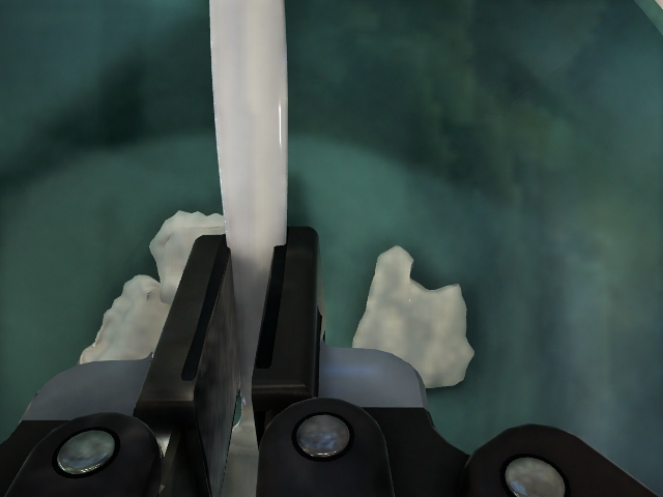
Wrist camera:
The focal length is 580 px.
Question: Where along the depth axis is pixel column 567, row 289, counting from the camera? Answer in a sentence.
Answer: The camera is separated from pixel column 567, row 289 by 11.9 cm.

Question: Depth-wise, the foam chip at column 393, row 309 or pixel column 587, row 161: which comes first? Answer in a sentence.
Answer: Of the foam chip at column 393, row 309 and pixel column 587, row 161, the one in front from the camera's view is pixel column 587, row 161.

Question: dist pixel column 587, row 161 to the foam chip at column 393, row 309? Answer in a sentence.
Answer: The Euclidean distance from pixel column 587, row 161 to the foam chip at column 393, row 309 measures 5.3 cm.

Question: Tell me how far into the scene pixel column 419, row 38 sits, measured from the camera. Answer in a sentence.
Answer: The distance from the camera to pixel column 419, row 38 is 11.2 cm.

Question: Let me check the distance from pixel column 397, row 167 to pixel column 76, row 198. Answer in a sentence.
Answer: Taking depth into account, pixel column 397, row 167 and pixel column 76, row 198 are 7.5 cm apart.

